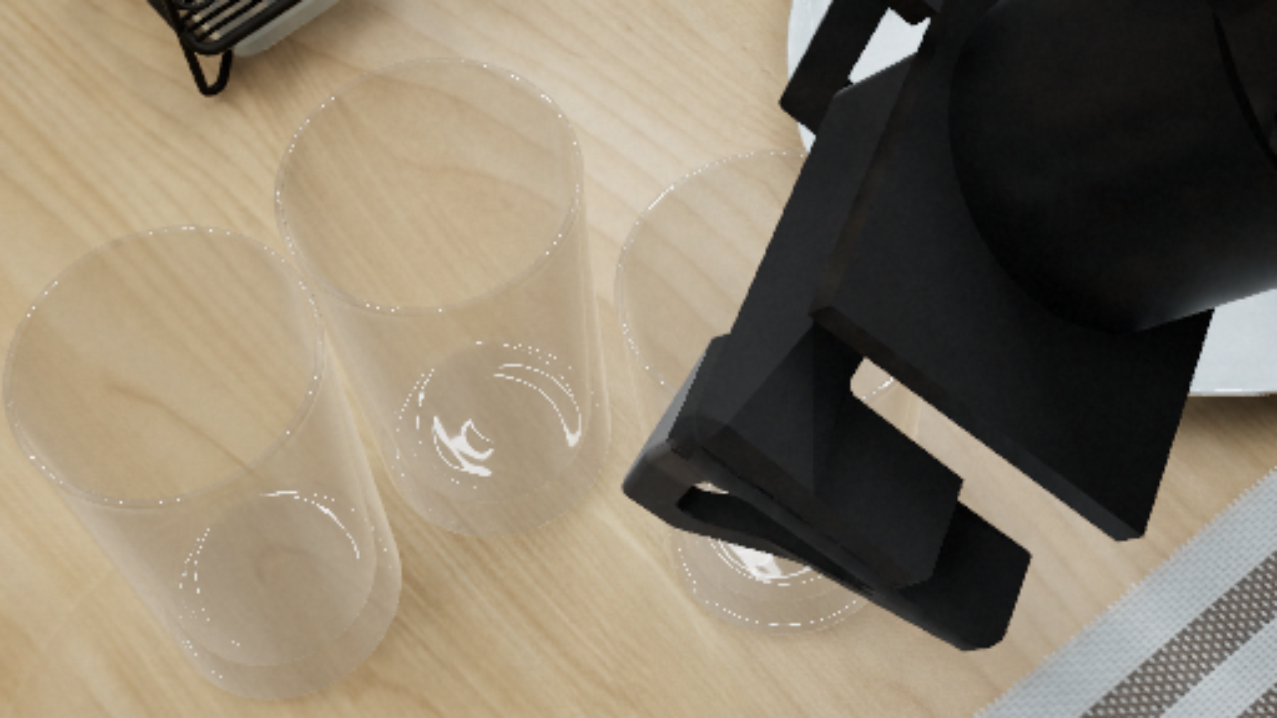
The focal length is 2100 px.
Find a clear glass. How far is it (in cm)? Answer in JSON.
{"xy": [205, 417], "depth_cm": 46.9}
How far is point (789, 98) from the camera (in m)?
0.43
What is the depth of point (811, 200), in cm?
33.0
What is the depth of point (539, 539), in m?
0.50
